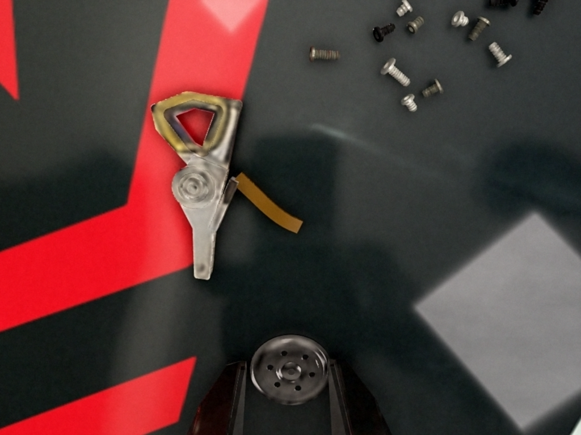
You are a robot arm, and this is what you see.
how far forward must the claw go to be level with the screw at column 317, row 54
(in centimetres) Answer in a sentence. -> Measured along the approach axis, the fingertips are short of the screw at column 317, row 54 by 2.3 centimetres.
Is the closest approach of the TCP's axis to the screw at column 317, row 54 within 4.3 centimetres? Yes or no? -> no
